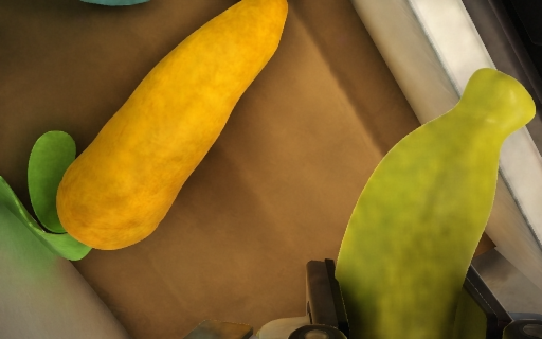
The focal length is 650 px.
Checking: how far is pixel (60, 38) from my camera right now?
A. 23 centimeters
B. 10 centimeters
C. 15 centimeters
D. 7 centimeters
A
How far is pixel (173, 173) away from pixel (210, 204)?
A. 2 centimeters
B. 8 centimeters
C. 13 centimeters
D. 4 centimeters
D
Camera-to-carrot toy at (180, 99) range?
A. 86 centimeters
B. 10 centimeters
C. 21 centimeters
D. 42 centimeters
C
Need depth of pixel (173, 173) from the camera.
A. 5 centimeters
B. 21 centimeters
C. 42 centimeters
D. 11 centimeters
B
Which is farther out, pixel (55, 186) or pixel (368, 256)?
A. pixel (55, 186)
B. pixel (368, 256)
A
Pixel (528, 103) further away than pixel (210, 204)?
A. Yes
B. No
B
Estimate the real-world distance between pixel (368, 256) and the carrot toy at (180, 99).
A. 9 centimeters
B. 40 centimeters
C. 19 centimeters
A
